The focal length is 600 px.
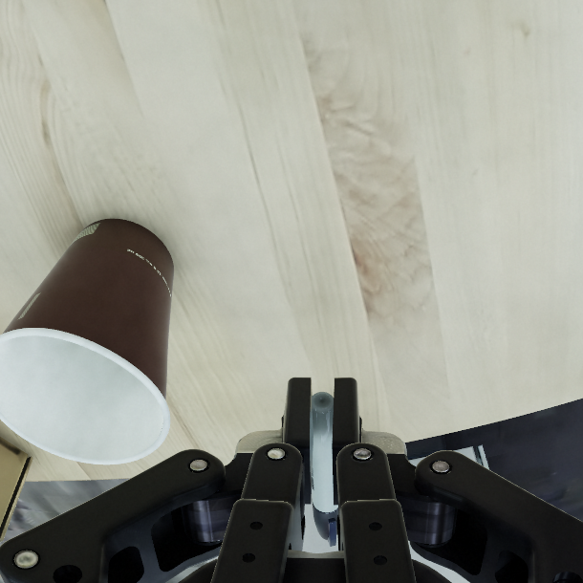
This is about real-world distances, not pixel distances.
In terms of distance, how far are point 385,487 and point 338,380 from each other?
55mm

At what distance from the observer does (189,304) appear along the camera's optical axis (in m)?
0.35

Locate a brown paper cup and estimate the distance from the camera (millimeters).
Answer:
(46,365), 297 millimeters

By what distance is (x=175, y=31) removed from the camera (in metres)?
0.25

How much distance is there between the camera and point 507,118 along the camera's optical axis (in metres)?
0.28

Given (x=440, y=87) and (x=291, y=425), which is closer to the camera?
(x=291, y=425)

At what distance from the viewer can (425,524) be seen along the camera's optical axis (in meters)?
0.14

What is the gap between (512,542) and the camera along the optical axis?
114mm

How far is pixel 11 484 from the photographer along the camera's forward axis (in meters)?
0.43

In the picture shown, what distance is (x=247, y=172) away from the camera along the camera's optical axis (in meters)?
0.30

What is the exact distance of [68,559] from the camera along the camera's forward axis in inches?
4.23

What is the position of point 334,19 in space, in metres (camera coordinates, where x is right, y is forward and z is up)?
(0.019, 0.249, 0.122)

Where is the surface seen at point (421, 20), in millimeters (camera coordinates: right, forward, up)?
(60, 249, 123)

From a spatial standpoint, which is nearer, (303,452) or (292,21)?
(303,452)

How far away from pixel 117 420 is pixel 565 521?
0.23 m

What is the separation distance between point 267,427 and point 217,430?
3.6 centimetres

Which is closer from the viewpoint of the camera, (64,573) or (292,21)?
(64,573)

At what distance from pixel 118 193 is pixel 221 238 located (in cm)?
6.0
